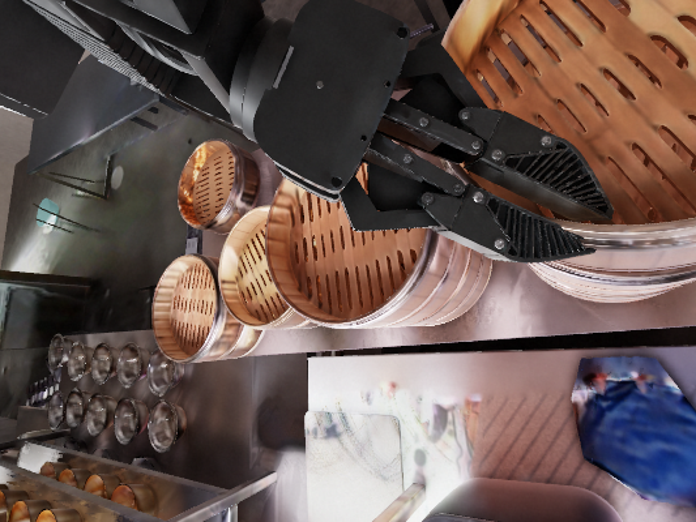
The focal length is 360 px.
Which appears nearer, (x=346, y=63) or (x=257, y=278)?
(x=346, y=63)

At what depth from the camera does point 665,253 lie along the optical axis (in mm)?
168

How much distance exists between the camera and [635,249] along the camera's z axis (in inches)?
6.47

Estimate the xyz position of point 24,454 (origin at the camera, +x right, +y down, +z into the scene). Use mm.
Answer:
(-1250, 747, 1417)

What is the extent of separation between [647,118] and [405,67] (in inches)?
5.42

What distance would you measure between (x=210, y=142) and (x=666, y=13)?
0.823m

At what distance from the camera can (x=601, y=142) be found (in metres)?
0.205

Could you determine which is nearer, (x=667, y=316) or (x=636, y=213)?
(x=636, y=213)

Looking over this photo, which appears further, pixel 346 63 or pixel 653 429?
pixel 653 429

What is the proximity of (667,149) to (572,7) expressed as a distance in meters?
0.115

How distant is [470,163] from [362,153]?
0.064m

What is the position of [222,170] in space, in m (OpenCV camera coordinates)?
(-0.295, -0.214, 0.857)

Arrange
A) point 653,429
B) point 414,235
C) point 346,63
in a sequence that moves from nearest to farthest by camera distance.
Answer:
1. point 346,63
2. point 414,235
3. point 653,429

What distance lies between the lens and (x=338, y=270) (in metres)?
0.414

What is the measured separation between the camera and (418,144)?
0.185 m

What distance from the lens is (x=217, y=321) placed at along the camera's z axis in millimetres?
653

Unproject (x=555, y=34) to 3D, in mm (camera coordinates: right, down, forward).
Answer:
(133, -146, 232)

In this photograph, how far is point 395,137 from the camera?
0.628ft

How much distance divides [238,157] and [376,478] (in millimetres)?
719

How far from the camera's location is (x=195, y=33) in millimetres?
126

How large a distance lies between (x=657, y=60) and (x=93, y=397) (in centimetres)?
175.6

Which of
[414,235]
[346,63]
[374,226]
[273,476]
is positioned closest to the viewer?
[346,63]

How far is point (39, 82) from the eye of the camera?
0.191 meters
